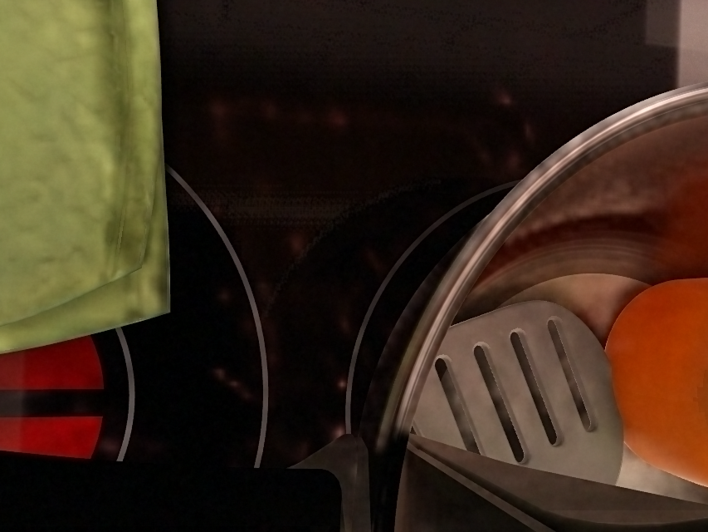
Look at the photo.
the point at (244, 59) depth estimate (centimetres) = 13.4
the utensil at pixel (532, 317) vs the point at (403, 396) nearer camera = point at (403, 396)
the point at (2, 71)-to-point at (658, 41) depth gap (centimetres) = 4.0
